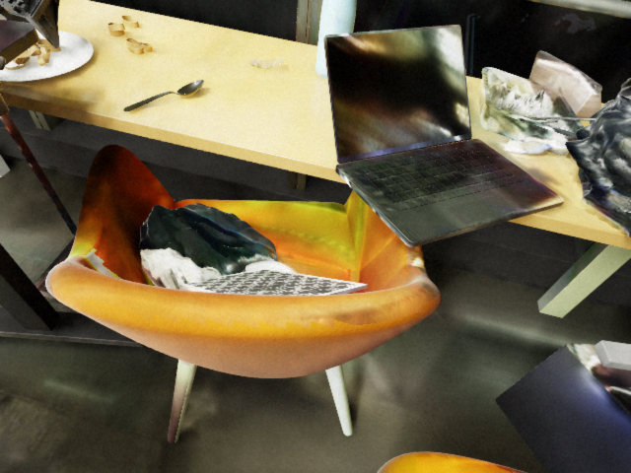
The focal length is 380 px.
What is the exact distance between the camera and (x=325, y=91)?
2.616 feet

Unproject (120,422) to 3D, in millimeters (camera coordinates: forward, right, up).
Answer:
(1008, -513, -490)

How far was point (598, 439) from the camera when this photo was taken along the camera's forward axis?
2.789 feet

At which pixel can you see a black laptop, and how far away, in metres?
(428,190), 0.593 metres

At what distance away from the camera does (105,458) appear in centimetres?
95.1

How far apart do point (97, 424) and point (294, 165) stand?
88.7 cm

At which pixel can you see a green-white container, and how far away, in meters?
[502,92], 0.790 meters

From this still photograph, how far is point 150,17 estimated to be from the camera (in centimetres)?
96.5

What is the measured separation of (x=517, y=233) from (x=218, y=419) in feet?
3.715

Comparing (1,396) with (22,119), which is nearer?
(1,396)

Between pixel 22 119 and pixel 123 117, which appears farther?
pixel 22 119

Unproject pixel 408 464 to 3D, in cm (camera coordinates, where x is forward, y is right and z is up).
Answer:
(44.3, 10.8, -26.5)

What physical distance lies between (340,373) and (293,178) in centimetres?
71.4

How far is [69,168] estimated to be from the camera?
154.2cm

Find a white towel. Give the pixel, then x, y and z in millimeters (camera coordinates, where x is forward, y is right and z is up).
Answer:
[167,274], at (704, -273, -70)

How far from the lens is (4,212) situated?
56.73 inches

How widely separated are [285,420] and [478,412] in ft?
1.838

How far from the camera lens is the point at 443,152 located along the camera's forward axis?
2.186 ft

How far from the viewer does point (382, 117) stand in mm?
649

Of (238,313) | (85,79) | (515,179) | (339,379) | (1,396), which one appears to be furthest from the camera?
(1,396)
